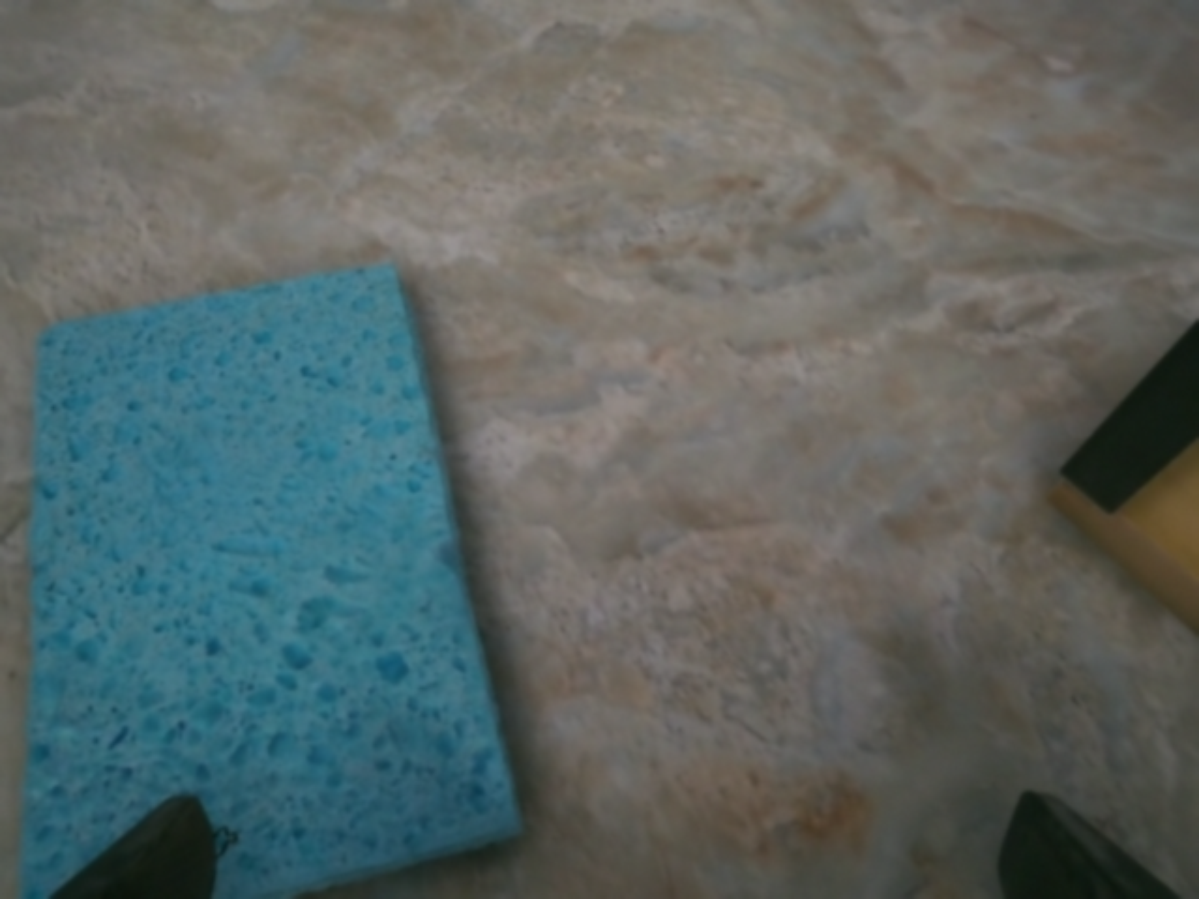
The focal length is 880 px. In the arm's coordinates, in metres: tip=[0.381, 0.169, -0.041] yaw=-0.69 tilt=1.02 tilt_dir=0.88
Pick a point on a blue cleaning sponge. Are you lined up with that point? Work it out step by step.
Blue cleaning sponge: pixel (310, 555)
Going straight down, the gripper lands at: (600, 863)
Offset right in the picture ≈ -0.053 m
Offset up in the picture ≈ 0.050 m
Picture right, in the arm's axes = (cos(yaw), sin(yaw)) = (cos(-0.69), sin(-0.69)) = (0.771, -0.637)
Picture up, in the arm's axes = (-sin(yaw), cos(yaw)) = (0.637, 0.771)
Move = offset right × picture right + offset up × picture up = -0.053 × (0.771, -0.637) + 0.050 × (0.637, 0.771) = (-0.009, 0.072) m
Target = tip + move = (0.381, 0.169) + (-0.009, 0.072) = (0.372, 0.241) m
Distance to move = √((-0.009)² + 0.072²) = 0.073 m
Lined up (within 0.02 m)? 0.073 ≥ 0.02, so no
